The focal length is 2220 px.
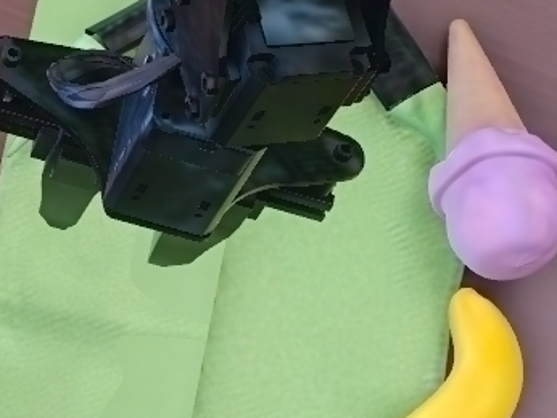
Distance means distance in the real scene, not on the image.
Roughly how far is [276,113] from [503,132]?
18.3 centimetres

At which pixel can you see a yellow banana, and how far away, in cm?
(483, 417), 65.8 cm

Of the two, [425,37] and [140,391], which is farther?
[425,37]

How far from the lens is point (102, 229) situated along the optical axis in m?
0.683

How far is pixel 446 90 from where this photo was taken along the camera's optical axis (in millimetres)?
711

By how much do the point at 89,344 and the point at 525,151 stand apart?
0.470ft

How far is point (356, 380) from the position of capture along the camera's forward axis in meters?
0.679

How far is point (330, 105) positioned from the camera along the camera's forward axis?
1.652 ft

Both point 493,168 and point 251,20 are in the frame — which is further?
point 493,168

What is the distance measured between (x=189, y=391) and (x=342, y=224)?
0.072 m

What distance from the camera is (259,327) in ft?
2.235

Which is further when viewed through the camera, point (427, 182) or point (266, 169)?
point (427, 182)

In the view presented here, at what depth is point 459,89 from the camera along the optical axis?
2.271 ft

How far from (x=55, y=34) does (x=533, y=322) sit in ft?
0.574

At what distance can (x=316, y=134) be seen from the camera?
51.6 centimetres

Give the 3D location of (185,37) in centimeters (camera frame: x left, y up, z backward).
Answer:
(2.1, 3.9, -50.2)

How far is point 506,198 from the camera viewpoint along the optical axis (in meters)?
0.658

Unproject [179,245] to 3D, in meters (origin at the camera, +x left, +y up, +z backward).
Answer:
(0.027, -0.010, -0.605)
